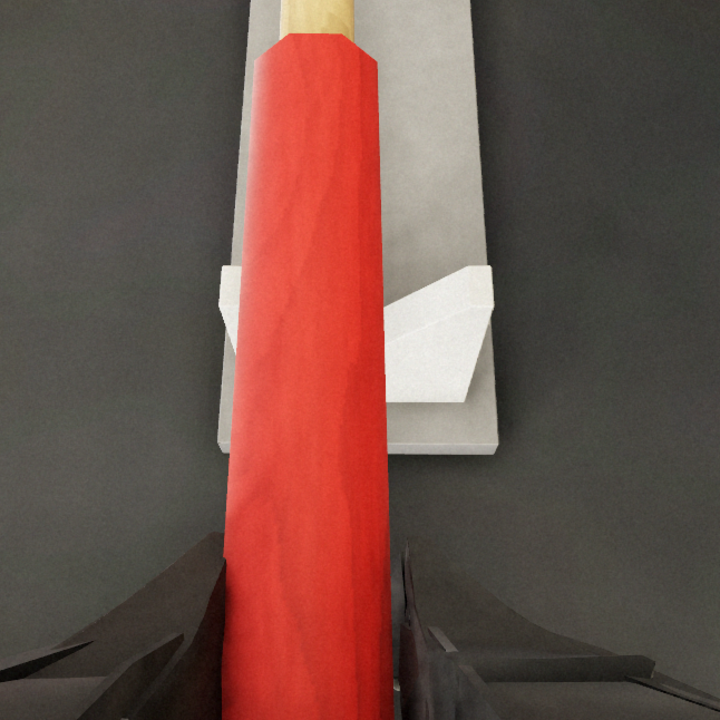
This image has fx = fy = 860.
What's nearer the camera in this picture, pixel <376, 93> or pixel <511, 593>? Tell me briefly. For pixel <376, 93> versus pixel <511, 593>, closer to the camera is pixel <376, 93>.
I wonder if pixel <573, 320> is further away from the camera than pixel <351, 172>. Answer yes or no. Yes.
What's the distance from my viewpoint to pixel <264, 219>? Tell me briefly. Pixel <264, 219> is at a depth of 8.4 cm.
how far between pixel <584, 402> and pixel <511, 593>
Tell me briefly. Measured in 3D, the distance from pixel <584, 402> to pixel <511, 593> is 3.4 cm.
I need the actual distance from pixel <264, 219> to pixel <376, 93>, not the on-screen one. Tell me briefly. distance from pixel <264, 219> to pixel <376, 93> is roughly 2.2 cm
